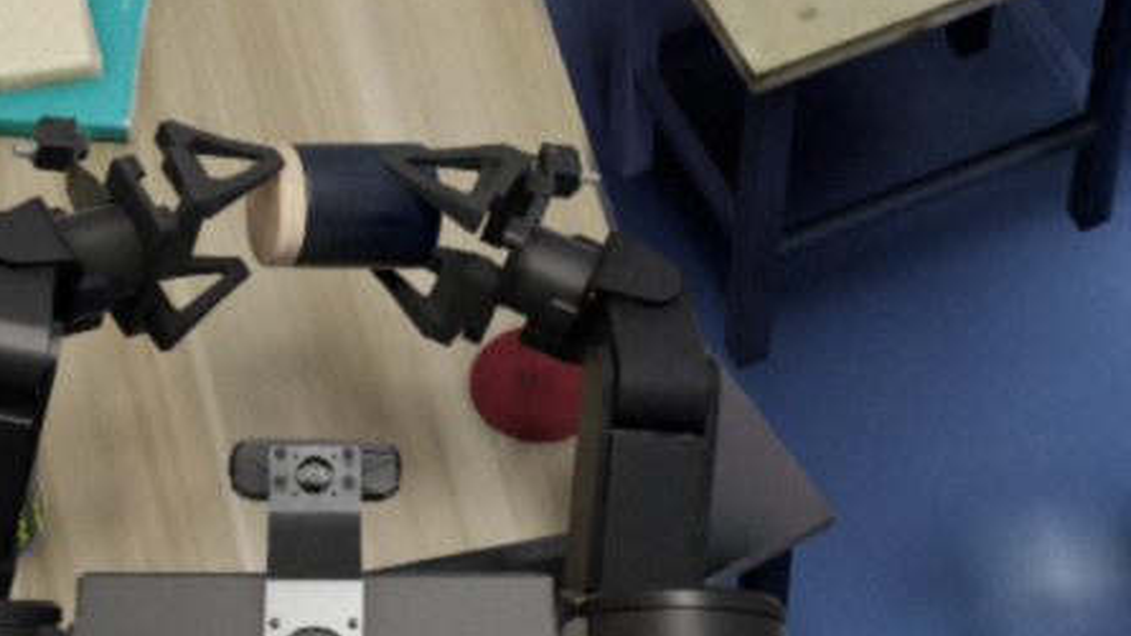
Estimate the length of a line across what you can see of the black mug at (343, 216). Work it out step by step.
Physical size ~ 7.8 cm
Edge pixels: (343, 143), (343, 269)
Apparent size = 269 - 143 = 126 px
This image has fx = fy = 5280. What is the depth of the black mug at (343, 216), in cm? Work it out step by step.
Distance from the camera = focal length * physical size / apparent size = 5280 * 7.8 / 126 = 326.9 cm
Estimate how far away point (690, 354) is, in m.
3.240
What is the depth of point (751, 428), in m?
3.845
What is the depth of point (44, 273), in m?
3.151
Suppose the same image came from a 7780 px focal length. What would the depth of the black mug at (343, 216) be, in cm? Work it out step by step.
Distance from the camera = focal length * physical size / apparent size = 7780 * 7.8 / 126 = 481.6 cm
